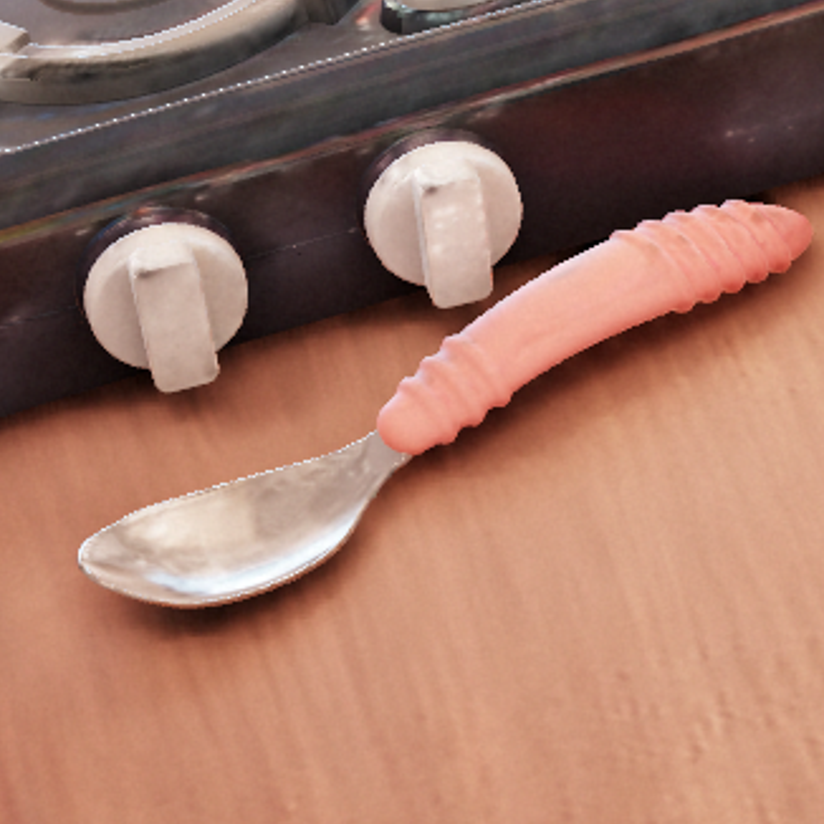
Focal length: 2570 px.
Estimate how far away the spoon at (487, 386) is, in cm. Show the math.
True span ≈ 12.7 cm
Edge pixels: (127, 596), (792, 210)
Span in pixels = √((792 − 127)² + (596 − 210)²) = 769 px
Distance = focal length × true span / span in pixels = 2570 × 12.7 / 769 = 42.4 cm
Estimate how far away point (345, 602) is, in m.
0.395
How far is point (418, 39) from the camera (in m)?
0.435
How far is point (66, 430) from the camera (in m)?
0.437
